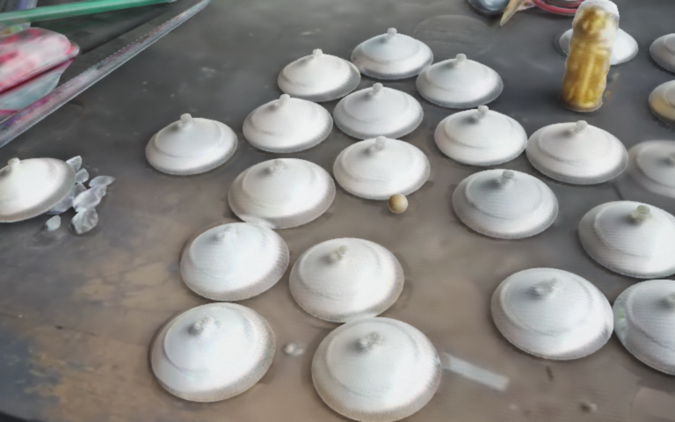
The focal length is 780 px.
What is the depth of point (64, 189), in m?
0.234
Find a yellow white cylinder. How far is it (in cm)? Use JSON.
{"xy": [589, 19], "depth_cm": 24.0}
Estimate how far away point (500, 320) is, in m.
0.192
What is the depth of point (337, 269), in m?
0.199
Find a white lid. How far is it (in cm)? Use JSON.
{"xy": [283, 197], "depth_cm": 22.4}
